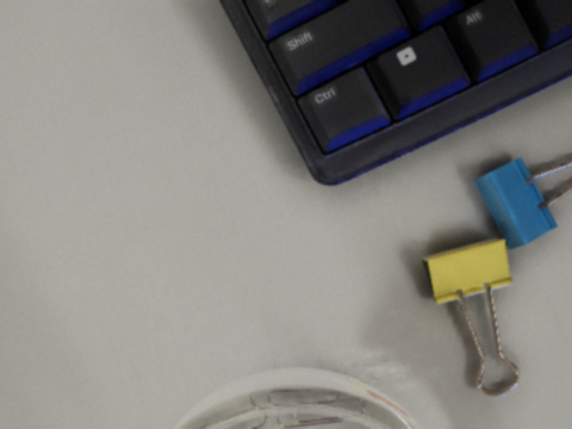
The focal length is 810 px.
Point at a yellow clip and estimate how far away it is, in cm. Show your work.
Location: (471, 277)
Edges: (462, 246), (501, 394)
Apparent span = sqrt((501 - 462)^2 + (394 - 246)^2) = 153 px
True span ≈ 5.0 cm
Depth = focal length * true span / apparent span = 810 * 5.0 / 153 = 26.5 cm
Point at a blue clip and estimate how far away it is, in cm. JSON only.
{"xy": [507, 204], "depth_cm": 25.6}
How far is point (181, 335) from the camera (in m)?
0.27
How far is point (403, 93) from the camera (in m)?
0.25
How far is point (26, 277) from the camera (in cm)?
26.6
